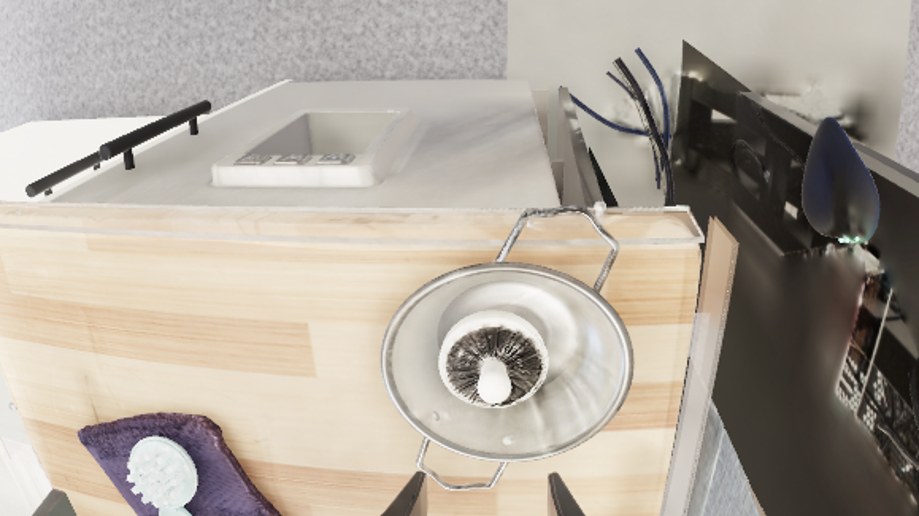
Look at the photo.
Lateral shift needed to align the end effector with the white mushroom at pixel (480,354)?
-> 5 mm to the left.
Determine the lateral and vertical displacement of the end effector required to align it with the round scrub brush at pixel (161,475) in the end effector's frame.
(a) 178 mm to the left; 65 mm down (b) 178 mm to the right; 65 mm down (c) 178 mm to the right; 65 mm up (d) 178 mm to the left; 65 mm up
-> a
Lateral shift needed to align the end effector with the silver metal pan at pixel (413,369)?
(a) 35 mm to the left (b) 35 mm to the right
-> a
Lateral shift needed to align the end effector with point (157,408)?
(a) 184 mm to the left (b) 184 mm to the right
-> a
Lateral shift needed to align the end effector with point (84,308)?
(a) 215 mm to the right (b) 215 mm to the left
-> b
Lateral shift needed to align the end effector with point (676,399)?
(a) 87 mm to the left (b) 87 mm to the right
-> b
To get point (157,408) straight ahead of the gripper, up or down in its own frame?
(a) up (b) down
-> b
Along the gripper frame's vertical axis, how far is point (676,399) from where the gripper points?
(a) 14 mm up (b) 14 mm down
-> b
